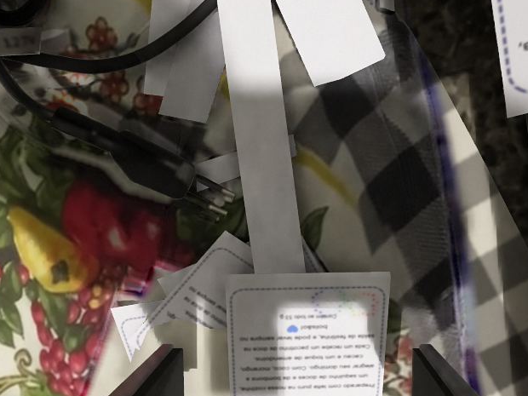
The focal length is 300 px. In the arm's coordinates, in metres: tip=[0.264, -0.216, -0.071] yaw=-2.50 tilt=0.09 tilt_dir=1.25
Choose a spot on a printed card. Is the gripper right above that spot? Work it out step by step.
Printed card: at (327, 355)
Spot straight below the gripper: (302, 352)
Gap right in the image ≈ 0.010 m
Gap up in the image ≈ -0.001 m
Image right, in the arm's axes = (cos(yaw), sin(yaw)) = (cos(-2.50), sin(-2.50)) = (-0.801, -0.598)
Image up, in the arm's axes = (-sin(yaw), cos(yaw)) = (0.598, -0.801)
Move = gap right · image right + gap up · image up = 0.010 · (-0.801, -0.598) + (-0.001) · (0.598, -0.801) = (-0.009, -0.005) m
New position = tip + move = (0.264, -0.216) + (-0.009, -0.005) = (0.255, -0.221) m
Distance to move = √((-0.009)² + (-0.005)²) = 0.010 m
Lined up (within 0.02 m)? 0.010 < 0.02, so yes
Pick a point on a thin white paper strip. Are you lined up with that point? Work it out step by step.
Thin white paper strip: at (266, 190)
Spot straight below the gripper: (302, 352)
Gap right in the image ≈ -0.013 m
Gap up in the image ≈ 0.063 m
Image right, in the arm's axes = (cos(yaw), sin(yaw)) = (cos(-2.50), sin(-2.50)) = (-0.801, -0.598)
Image up, in the arm's axes = (-sin(yaw), cos(yaw)) = (0.598, -0.801)
Move = gap right · image right + gap up · image up = -0.013 · (-0.801, -0.598) + 0.063 · (0.598, -0.801) = (0.048, -0.043) m
New position = tip + move = (0.264, -0.216) + (0.048, -0.043) = (0.312, -0.259) m
Distance to move = √(0.048² + (-0.043)²) = 0.064 m
Lined up (within 0.02 m)? 0.064 ≥ 0.02, so no
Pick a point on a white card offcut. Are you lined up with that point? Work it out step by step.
White card offcut: at (317, 27)
Spot straight below the gripper: (302, 352)
Gap right in the image ≈ 0.005 m
Gap up in the image ≈ 0.120 m
Image right, in the arm's axes = (cos(yaw), sin(yaw)) = (cos(-2.50), sin(-2.50)) = (-0.801, -0.598)
Image up, in the arm's axes = (-sin(yaw), cos(yaw)) = (0.598, -0.801)
Move = gap right · image right + gap up · image up = 0.005 · (-0.801, -0.598) + 0.120 · (0.598, -0.801) = (0.068, -0.099) m
New position = tip + move = (0.264, -0.216) + (0.068, -0.099) = (0.332, -0.315) m
Distance to move = √(0.068² + (-0.099)²) = 0.120 m
Lined up (within 0.02 m)? 0.120 ≥ 0.02, so no
